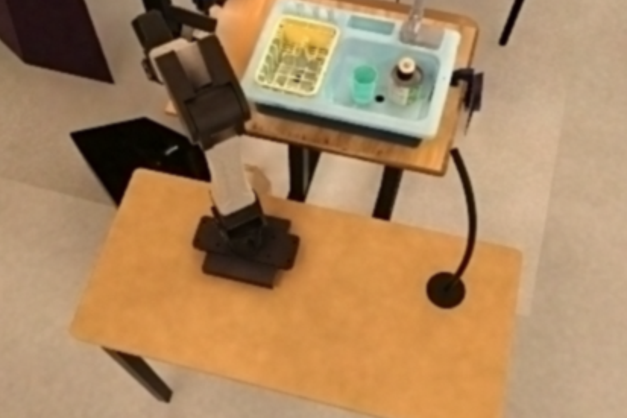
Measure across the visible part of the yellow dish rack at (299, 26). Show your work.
Physical span ≈ 13.1 cm
Edge pixels: (267, 44), (326, 67)
Span in pixels = √((326 - 267)² + (67 - 44)²) = 63 px
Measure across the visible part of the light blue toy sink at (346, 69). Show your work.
Physical span ≈ 39.9 cm
Edge pixels: (253, 48), (447, 92)
Span in pixels = √((447 - 253)² + (92 - 48)²) = 199 px
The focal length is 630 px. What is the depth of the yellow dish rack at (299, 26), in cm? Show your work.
Depth = focal length · physical span / span in pixels = 630 · 13.1 / 63 = 131.0 cm
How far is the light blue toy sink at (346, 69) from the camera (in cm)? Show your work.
Depth = focal length · physical span / span in pixels = 630 · 39.9 / 199 = 126.3 cm
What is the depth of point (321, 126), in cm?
130.6
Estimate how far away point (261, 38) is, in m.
1.30
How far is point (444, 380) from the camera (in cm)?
112.6
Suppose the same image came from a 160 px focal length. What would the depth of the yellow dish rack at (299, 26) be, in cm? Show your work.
Depth = focal length · physical span / span in pixels = 160 · 13.1 / 63 = 33.3 cm
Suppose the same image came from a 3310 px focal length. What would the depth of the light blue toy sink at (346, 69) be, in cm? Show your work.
Depth = focal length · physical span / span in pixels = 3310 · 39.9 / 199 = 663.7 cm
